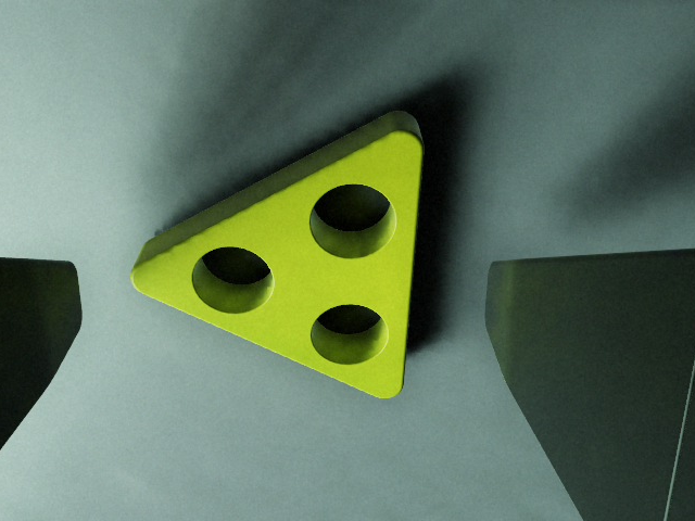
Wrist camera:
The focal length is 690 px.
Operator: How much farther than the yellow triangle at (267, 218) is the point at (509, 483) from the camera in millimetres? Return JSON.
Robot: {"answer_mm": 48}
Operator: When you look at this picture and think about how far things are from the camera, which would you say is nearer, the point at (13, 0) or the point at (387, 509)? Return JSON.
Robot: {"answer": "point at (13, 0)"}
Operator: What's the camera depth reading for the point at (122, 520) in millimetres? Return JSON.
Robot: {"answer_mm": 156}
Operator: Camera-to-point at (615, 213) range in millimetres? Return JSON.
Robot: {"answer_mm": 115}
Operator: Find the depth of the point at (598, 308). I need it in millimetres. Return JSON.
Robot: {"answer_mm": 71}
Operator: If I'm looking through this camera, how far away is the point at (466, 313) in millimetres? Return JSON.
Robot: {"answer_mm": 126}
